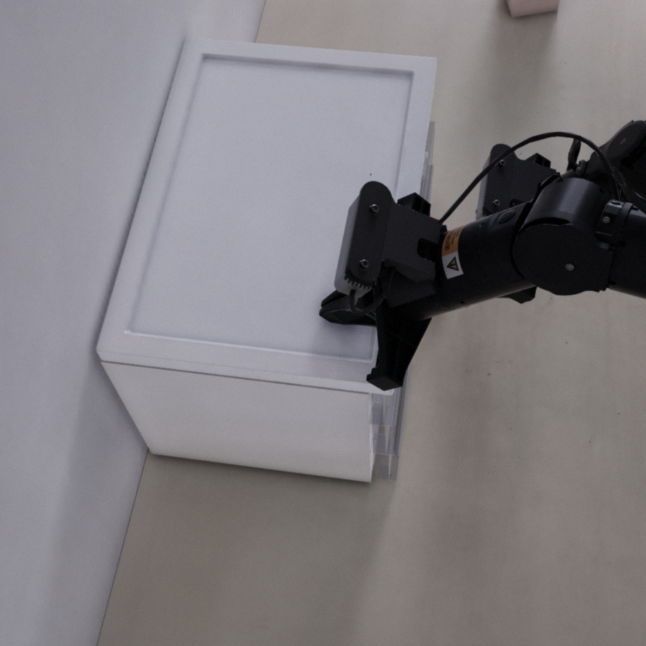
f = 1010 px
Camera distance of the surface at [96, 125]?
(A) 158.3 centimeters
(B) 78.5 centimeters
(B)
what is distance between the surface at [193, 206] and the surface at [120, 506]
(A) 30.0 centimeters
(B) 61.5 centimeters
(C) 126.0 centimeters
(A)
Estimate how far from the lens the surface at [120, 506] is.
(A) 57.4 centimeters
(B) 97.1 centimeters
(B)
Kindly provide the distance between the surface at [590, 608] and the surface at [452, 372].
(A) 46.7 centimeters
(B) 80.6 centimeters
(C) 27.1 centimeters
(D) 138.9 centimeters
(C)
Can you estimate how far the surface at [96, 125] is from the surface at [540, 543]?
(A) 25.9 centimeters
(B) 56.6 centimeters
(B)
